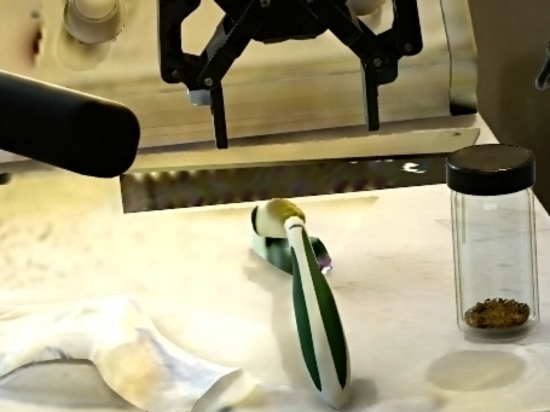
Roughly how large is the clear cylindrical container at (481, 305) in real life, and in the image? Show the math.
Physical span ~ 8.6 cm
Edges: (492, 196), (498, 340)
Apparent span = sqrt((498 - 492)**2 + (340 - 196)**2) = 144 px
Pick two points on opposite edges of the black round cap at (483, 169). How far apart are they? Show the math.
Physical span ~ 5.0 cm
Edges: (446, 169), (535, 169)
Apparent span = 535 - 446 = 89 px
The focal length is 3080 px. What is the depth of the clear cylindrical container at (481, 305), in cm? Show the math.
Depth = focal length * physical span / apparent span = 3080 * 8.6 / 144 = 183.9 cm
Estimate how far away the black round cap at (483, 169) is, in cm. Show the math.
Depth = focal length * physical span / apparent span = 3080 * 5.0 / 89 = 173.0 cm
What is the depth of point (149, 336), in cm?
177.8
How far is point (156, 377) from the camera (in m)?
1.73
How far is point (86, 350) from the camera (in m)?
1.78
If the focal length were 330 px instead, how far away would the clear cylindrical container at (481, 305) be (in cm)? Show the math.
Depth = focal length * physical span / apparent span = 330 * 8.6 / 144 = 19.7 cm
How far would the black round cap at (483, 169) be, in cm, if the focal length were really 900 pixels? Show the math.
Depth = focal length * physical span / apparent span = 900 * 5.0 / 89 = 50.6 cm
